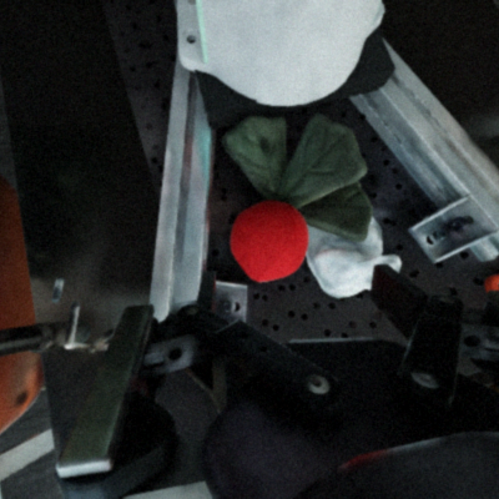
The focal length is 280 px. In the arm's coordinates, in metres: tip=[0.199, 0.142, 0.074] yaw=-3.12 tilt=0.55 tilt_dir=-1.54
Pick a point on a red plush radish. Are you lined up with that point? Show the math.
Red plush radish: at (331, 207)
Going straight down, the gripper lands at: (271, 286)
Offset right in the image ≈ 0.054 m
Offset up in the image ≈ 0.067 m
Image right, in the arm's axes = (cos(yaw), sin(yaw)) = (cos(-3.12), sin(-3.12)) = (-1.000, -0.022)
Image up, in the arm's axes = (-sin(yaw), cos(yaw)) = (0.022, -1.000)
Move = offset right × image right + offset up × image up = 0.054 × (-1.000, -0.022) + 0.067 × (0.022, -1.000) = (-0.053, -0.068) m
Goal = tip + move = (0.199, 0.142) + (-0.053, -0.068) = (0.146, 0.074) m
Length of the move = √((-0.053)² + (-0.068)²) = 0.086 m
Lined up (within 0.02 m)? 0.086 ≥ 0.02, so no
